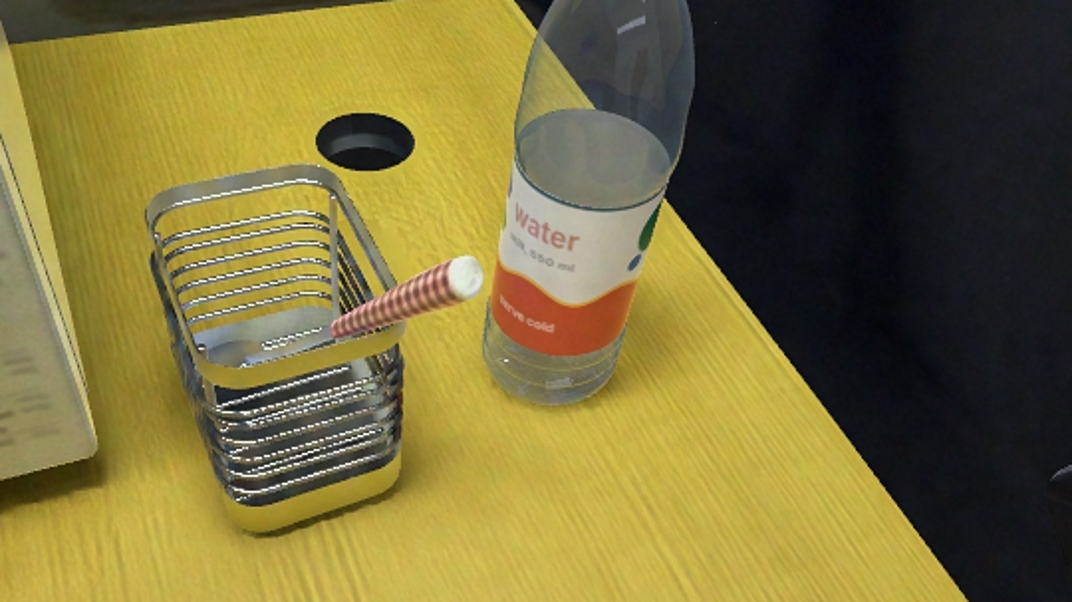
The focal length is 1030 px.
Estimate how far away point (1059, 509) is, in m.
0.107
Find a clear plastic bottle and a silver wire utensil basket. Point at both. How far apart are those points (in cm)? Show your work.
Clear plastic bottle: pixel (642, 76), depth ≈ 35.4 cm
Silver wire utensil basket: pixel (292, 414), depth ≈ 37.1 cm
Difference in the image plane ≈ 17.0 cm
Depth difference = 37.1 − 35.4 = 1.7 cm
Straight-line distance = √(difference in the image plane² + depth difference²) = √(17.0² + 1.7²) = 17.1 cm
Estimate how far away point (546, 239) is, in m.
0.405
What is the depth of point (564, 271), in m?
0.413
